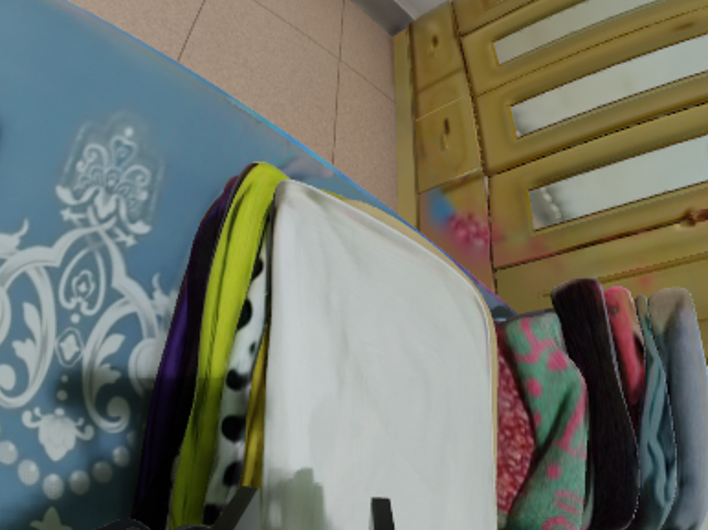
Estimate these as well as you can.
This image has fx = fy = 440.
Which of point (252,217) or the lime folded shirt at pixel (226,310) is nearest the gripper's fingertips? The lime folded shirt at pixel (226,310)
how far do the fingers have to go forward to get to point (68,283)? 0.114 meters
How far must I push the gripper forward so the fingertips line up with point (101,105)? 0.142 meters
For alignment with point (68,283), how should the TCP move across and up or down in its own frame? Left by 0.191 meters, then up by 0.094 meters
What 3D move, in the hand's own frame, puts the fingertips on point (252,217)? Left by 0.060 meters, then up by 0.140 meters, then forward by 0.146 meters
